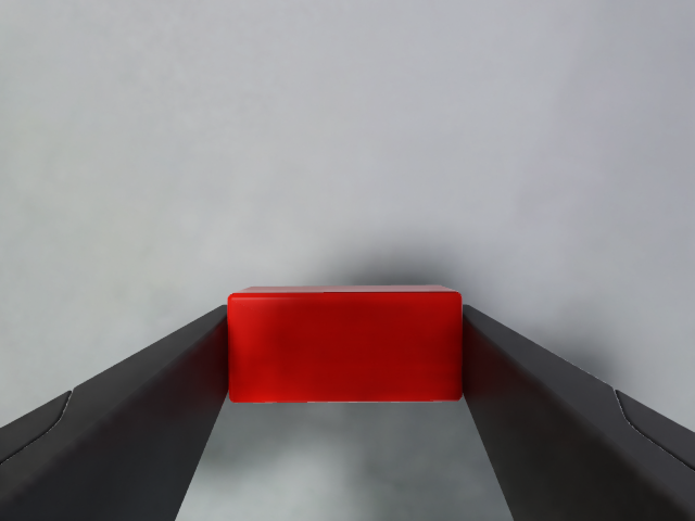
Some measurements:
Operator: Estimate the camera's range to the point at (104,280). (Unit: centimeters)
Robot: 12.3 centimeters
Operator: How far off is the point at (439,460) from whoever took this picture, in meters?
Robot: 0.124 meters
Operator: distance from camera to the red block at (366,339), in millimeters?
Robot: 66 millimeters
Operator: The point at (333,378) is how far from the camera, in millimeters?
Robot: 67 millimeters
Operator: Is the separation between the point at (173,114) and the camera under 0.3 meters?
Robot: Yep
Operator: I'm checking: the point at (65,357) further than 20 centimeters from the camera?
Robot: Nope
